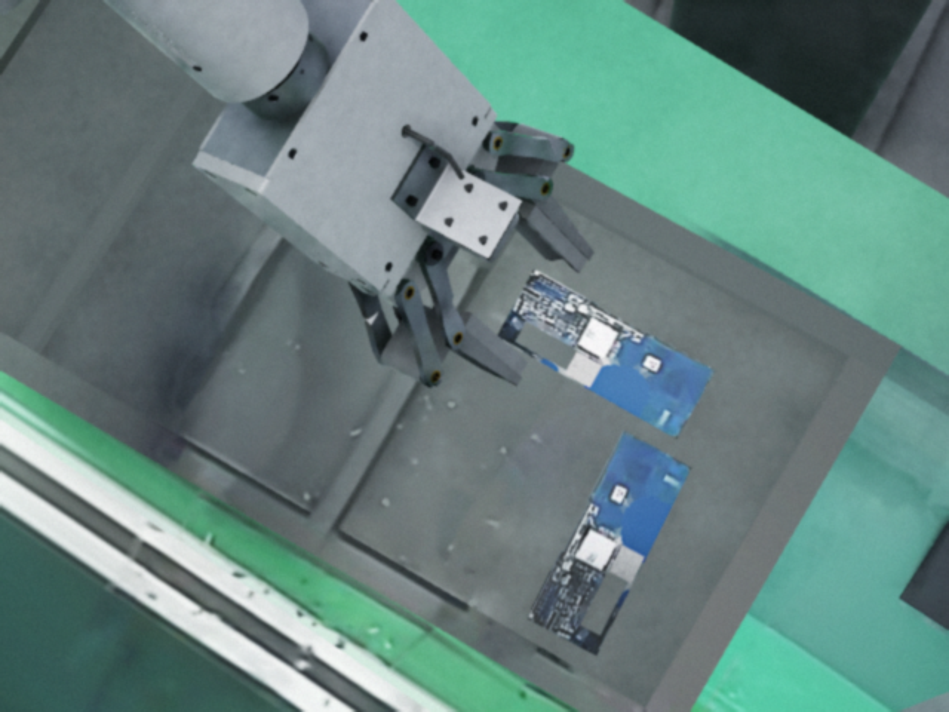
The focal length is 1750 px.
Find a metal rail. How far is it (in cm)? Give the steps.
Position in the image: (43, 479)
Edge pixels: (169, 633), (215, 565)
Apparent size = √((215 − 169)² + (633 − 565)²) = 82 px
True size ≈ 3.8 cm
Depth = focal length × true size / apparent size = 1750 × 3.8 / 82 = 81.1 cm
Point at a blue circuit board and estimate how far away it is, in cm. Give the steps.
Position in the image: (635, 476)
Edge pixels: (561, 637), (657, 447)
Apparent size = √((657 − 561)² + (637 − 447)²) = 213 px
True size ≈ 9.8 cm
Depth = focal length × true size / apparent size = 1750 × 9.8 / 213 = 80.5 cm
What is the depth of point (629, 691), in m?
0.801
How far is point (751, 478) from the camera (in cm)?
81.6
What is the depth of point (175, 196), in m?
0.850
